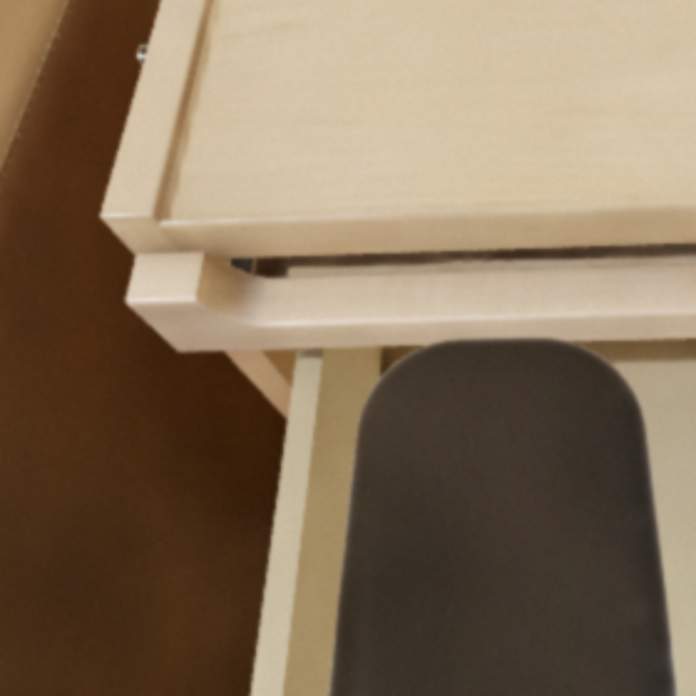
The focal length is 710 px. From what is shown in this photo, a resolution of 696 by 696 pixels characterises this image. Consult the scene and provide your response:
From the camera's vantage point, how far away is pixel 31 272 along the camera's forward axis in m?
0.330

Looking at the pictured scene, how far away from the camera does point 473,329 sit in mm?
227

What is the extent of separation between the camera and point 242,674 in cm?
51.2

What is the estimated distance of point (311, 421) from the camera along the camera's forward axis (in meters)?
0.286

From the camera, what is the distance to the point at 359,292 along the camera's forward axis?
9.27 inches

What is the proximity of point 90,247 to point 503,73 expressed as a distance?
22.4 centimetres

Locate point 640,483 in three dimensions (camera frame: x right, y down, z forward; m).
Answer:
(0.052, 0.024, 0.117)

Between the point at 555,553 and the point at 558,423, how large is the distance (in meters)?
0.024

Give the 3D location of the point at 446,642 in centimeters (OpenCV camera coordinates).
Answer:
(1.6, 4.7, 10.9)

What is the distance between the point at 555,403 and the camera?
12.6 centimetres

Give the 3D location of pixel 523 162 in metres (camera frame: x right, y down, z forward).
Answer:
(0.053, -0.055, 0.208)

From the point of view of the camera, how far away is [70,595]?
344mm

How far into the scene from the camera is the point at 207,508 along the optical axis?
471mm

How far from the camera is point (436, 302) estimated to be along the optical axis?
0.743 feet

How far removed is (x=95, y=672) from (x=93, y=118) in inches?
10.35
